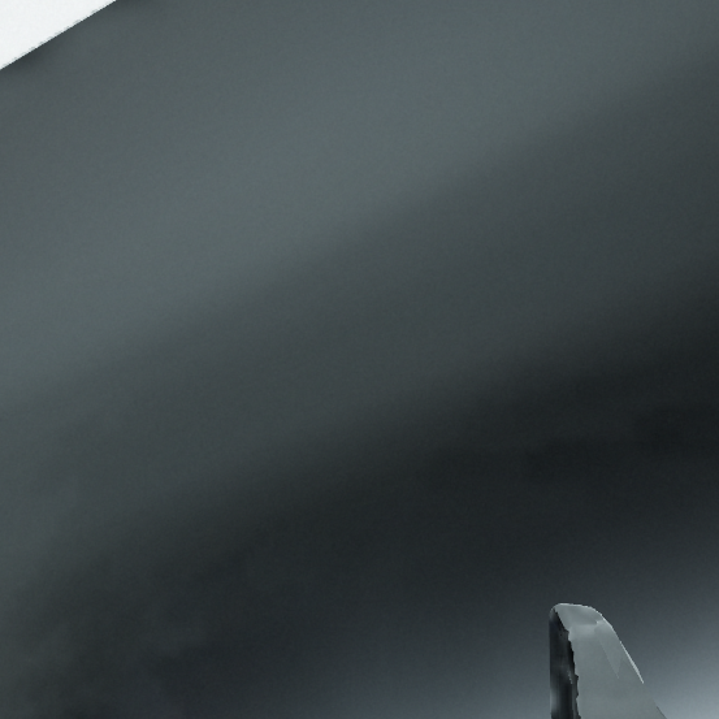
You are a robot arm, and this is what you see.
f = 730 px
Which is the closer of the two, the spot at [628, 702] or the spot at [206, 281]? Answer: spot at [628, 702]
Calculate the distance from the spot at [610, 337] to the spot at [648, 600]. Report lengths in millimeters. Just the number. Answer: 71
how far is it the spot at [628, 702] to the spot at [611, 35]
Report lengths in millimeters. Just the number. Answer: 172
